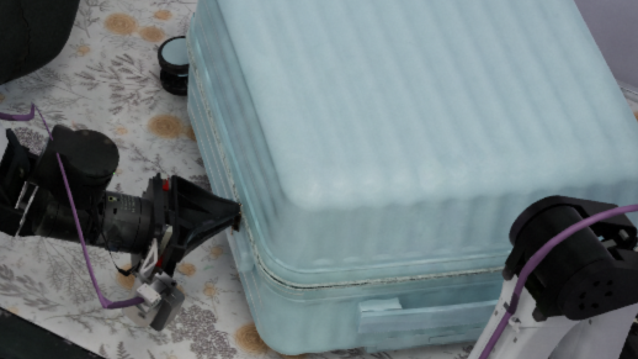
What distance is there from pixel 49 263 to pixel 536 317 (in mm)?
645

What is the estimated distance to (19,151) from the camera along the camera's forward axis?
2.04m

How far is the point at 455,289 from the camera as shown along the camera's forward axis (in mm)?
2151

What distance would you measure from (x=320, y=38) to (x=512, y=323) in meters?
0.47

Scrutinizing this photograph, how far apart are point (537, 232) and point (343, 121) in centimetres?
35.2

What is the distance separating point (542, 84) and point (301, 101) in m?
0.26

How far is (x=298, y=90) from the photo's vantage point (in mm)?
2110

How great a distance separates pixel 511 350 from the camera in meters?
1.83

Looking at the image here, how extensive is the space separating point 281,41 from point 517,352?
1.608 ft

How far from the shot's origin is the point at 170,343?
7.138ft

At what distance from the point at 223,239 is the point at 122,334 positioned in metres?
0.18

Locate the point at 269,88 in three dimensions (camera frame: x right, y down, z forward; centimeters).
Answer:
(-5.0, -9.2, 210.8)

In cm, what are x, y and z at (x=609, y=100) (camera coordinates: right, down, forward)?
(29.8, -8.1, 215.9)

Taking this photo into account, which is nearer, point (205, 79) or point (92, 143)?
point (92, 143)

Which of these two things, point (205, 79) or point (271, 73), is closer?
point (271, 73)

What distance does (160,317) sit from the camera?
2022mm

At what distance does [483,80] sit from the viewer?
84.84 inches

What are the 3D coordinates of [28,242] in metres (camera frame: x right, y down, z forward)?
(-0.312, 0.068, 2.250)

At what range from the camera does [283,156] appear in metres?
2.05

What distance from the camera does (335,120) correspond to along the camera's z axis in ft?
6.84

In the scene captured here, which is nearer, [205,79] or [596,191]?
[596,191]
